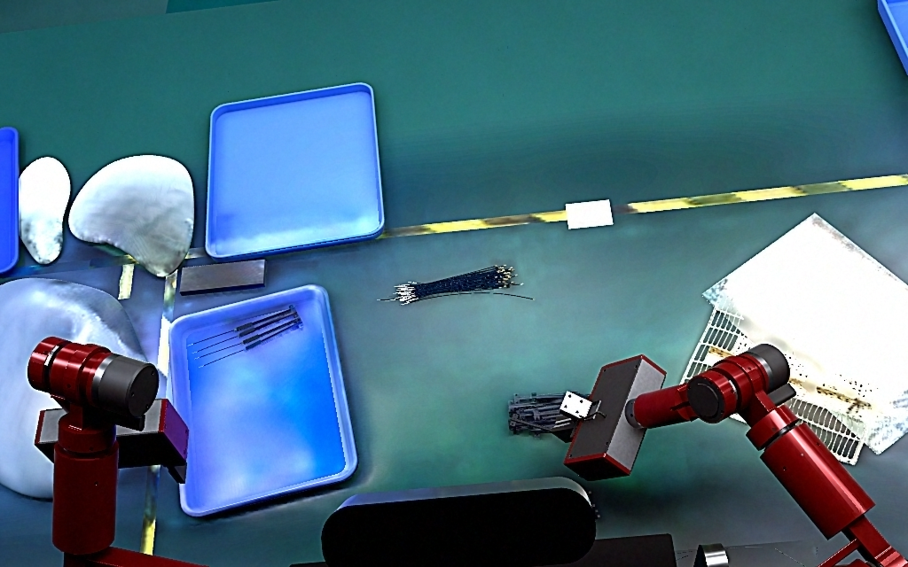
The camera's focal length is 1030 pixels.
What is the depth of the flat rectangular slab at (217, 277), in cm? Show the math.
True span ≈ 13.9 cm
Edge pixels: (180, 281), (265, 273)
Span in pixels = √((265 − 180)² + (281 − 273)²) = 85 px
Depth = focal length × true span ÷ span in pixels = 1030 × 13.9 ÷ 85 = 168.4 cm
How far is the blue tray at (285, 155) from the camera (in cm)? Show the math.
True span ≈ 29.5 cm
Edge pixels: (207, 185), (379, 159)
Span in pixels = √((379 − 207)² + (185 − 159)²) = 174 px
Depth = focal length × true span ÷ span in pixels = 1030 × 29.5 ÷ 174 = 174.6 cm
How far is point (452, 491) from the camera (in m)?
0.611
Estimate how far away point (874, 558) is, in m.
1.065
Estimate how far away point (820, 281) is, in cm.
152.0
